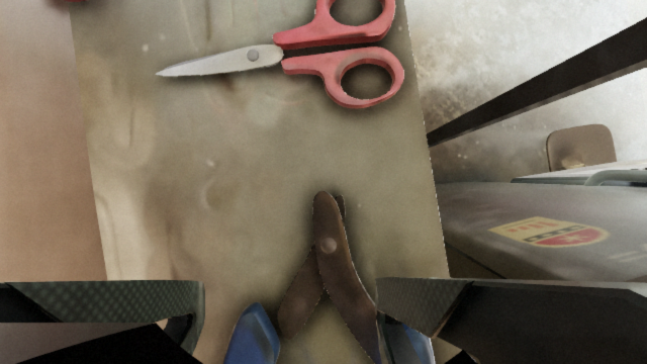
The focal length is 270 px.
- Of the spot at pixel 343,277 and the spot at pixel 582,243, which has the smaller depth?
= spot at pixel 343,277
- Which one is less deep in the scene, the red scissors located at 225,62 or the spot at pixel 471,34?
= red scissors located at 225,62
- Give the depth of the spot at pixel 219,247 relative to the camera. Use millimetres.
= 147
- What's the distance to the blue handled pliers located at 340,275 from the camera position? Use millimetres.
= 134
- I want to know how far the spot at pixel 127,304 is from the camera. Use millimetres.
= 52
